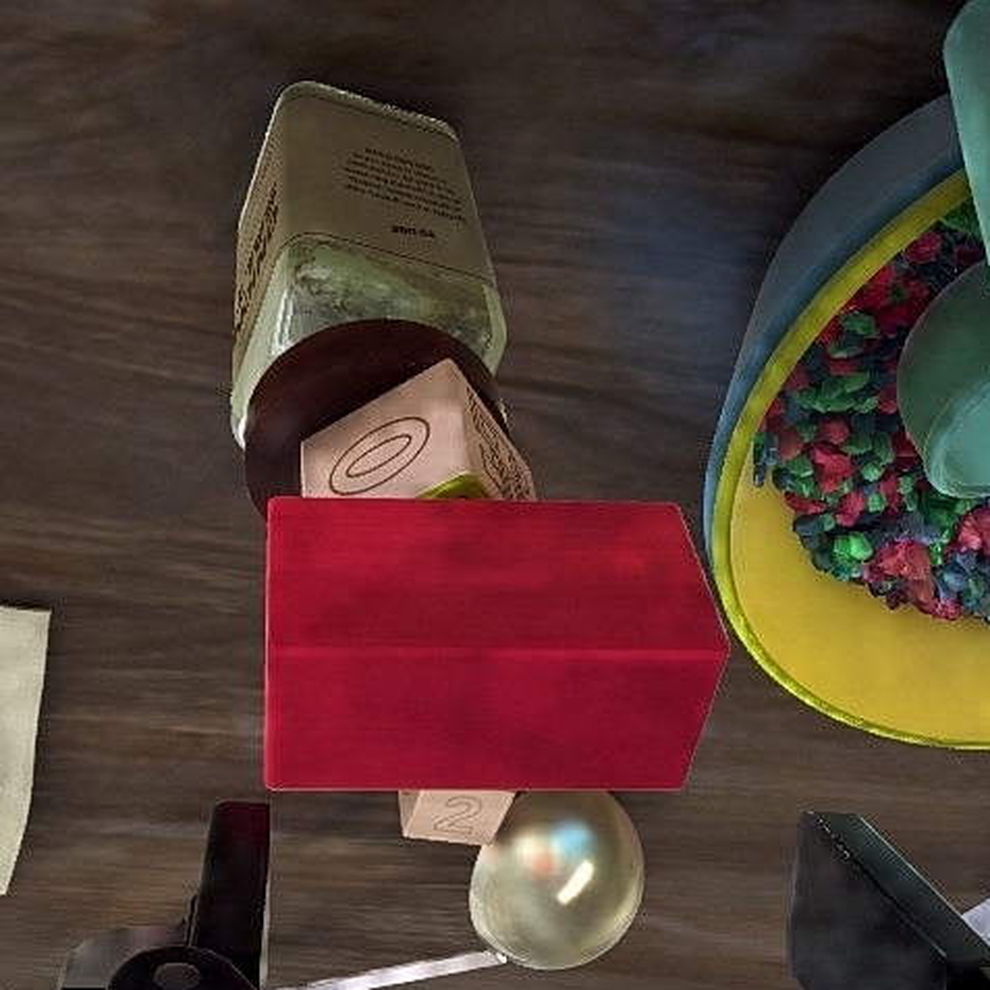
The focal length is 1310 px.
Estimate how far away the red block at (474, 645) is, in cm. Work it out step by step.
True size ≈ 5.8 cm
Opposite edges: (266, 643), (730, 648)
Size in the image = √((730 − 266)² + (648 − 643)²) = 464 px
Distance from the camera = focal length × true size ÷ size in the image = 1310 × 5.8 ÷ 464 = 16.4 cm
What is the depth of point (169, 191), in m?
0.302
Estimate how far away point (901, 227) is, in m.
0.231
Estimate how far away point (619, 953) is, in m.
0.517
